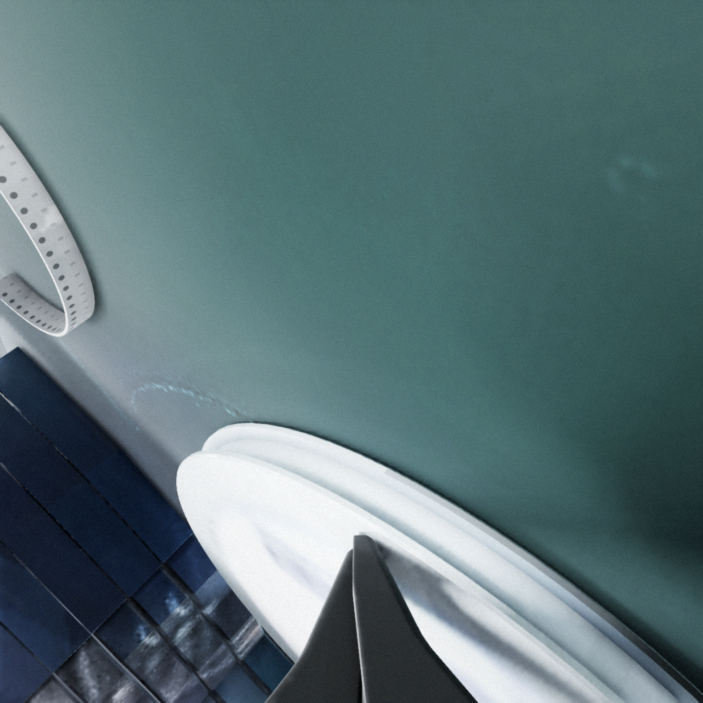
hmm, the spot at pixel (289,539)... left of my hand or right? Left for the spot at pixel (289,539).
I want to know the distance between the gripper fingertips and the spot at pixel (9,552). approx 18.0 cm
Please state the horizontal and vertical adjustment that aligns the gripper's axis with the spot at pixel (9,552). The sideways and vertical offset from the gripper's axis to the spot at pixel (9,552) is 12.9 cm left and 8.5 cm down.
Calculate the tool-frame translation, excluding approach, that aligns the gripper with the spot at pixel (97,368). The gripper should go 8.4 cm left and 1.1 cm down.
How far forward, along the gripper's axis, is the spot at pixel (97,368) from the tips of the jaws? Looks like 9.6 cm.
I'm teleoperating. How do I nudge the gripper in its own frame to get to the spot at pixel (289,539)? In the end effector's own frame, reaching the spot at pixel (289,539) takes a move of 1.5 cm left, 1.4 cm down and 2.2 cm forward.
